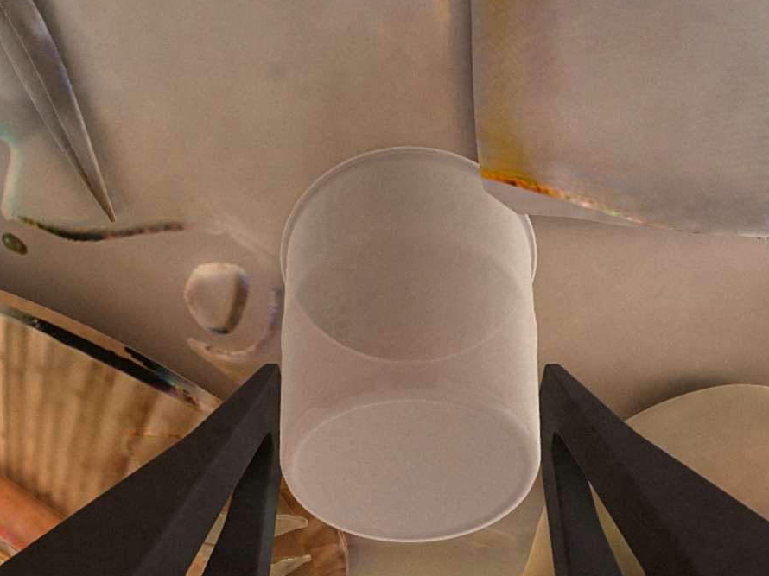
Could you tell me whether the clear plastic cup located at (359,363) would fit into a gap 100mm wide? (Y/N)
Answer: Y.
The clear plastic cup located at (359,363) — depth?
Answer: 9.1cm.
